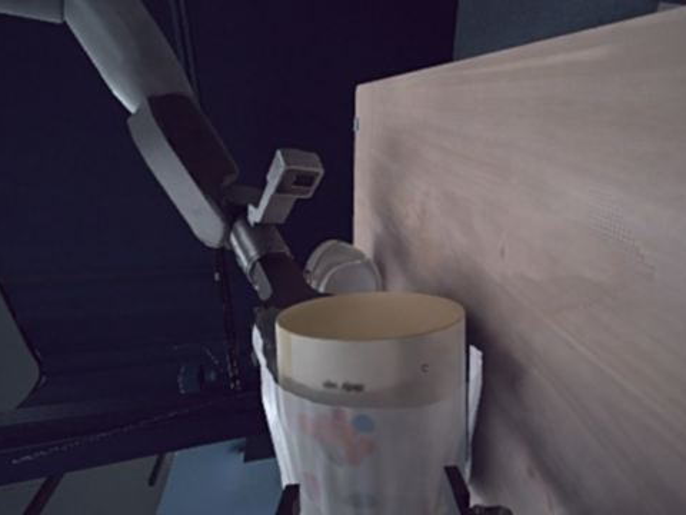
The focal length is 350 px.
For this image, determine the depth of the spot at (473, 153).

0.22 m, roughly.

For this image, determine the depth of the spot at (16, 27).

1.35 m, roughly.

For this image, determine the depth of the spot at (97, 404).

1.67 m, roughly.

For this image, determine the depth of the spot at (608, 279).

0.12 m, roughly.

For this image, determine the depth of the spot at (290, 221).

1.67 m, roughly.

